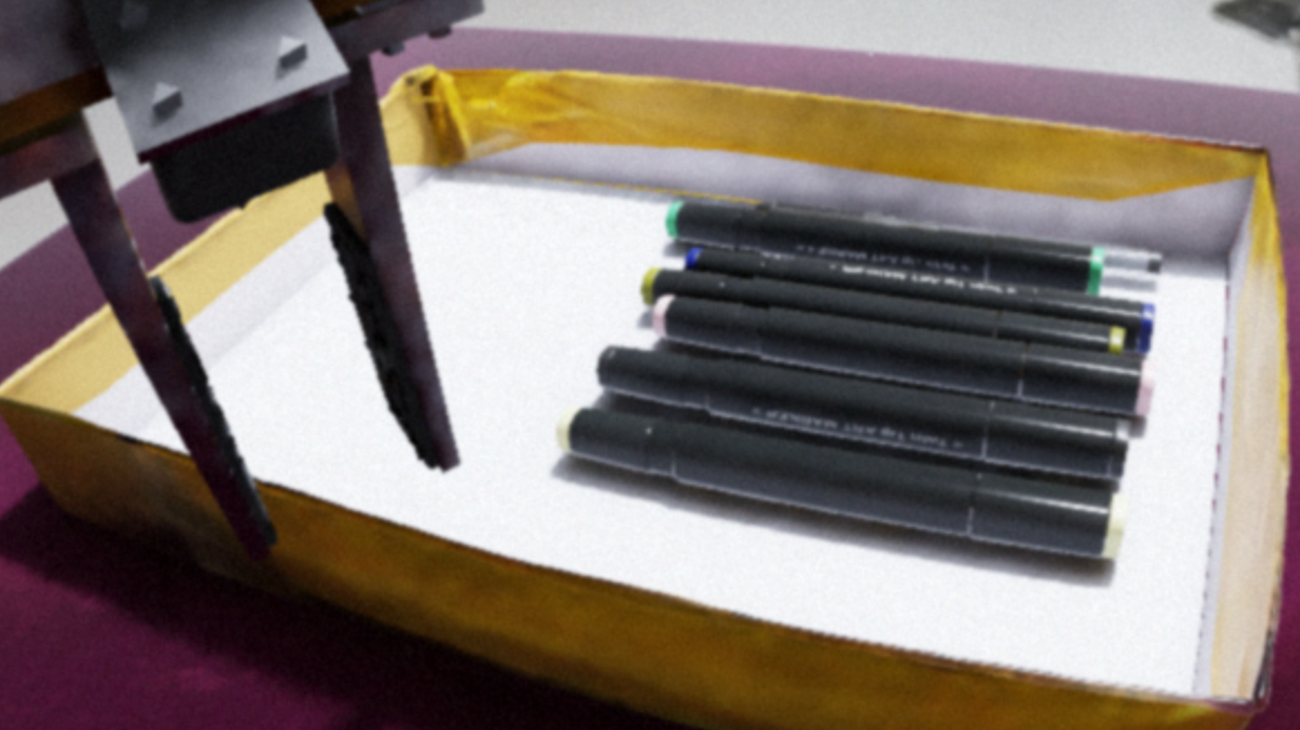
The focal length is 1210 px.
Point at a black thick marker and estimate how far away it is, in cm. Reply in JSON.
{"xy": [966, 423], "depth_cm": 30.6}
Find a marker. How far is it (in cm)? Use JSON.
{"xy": [733, 465], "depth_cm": 29.9}
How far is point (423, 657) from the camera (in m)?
0.26
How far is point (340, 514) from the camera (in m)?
0.25
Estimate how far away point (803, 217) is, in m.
0.41
